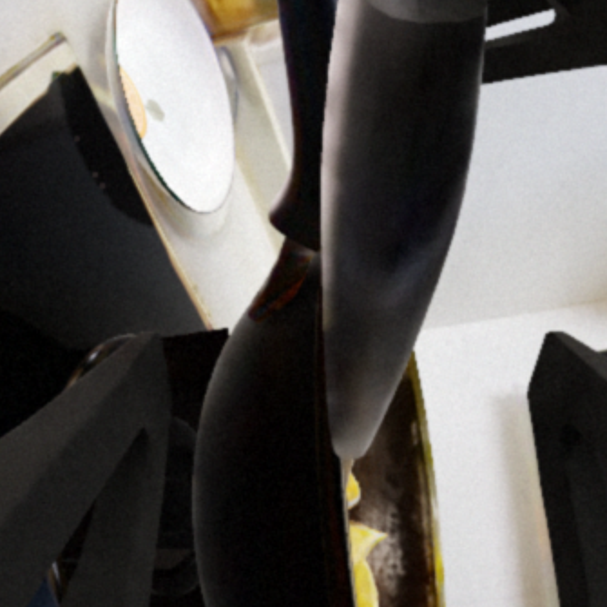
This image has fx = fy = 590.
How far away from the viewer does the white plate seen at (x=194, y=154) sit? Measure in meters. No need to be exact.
About 0.49 m.

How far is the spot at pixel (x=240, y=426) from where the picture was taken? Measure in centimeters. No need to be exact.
That's 20 cm.

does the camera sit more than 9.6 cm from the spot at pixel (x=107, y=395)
no

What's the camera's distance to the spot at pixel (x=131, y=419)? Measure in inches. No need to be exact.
That's 3 in.

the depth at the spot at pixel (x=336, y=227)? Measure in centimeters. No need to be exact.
The camera is 7 cm from the spot at pixel (x=336, y=227).

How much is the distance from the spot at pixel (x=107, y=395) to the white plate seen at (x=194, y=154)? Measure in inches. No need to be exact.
Around 18 in.

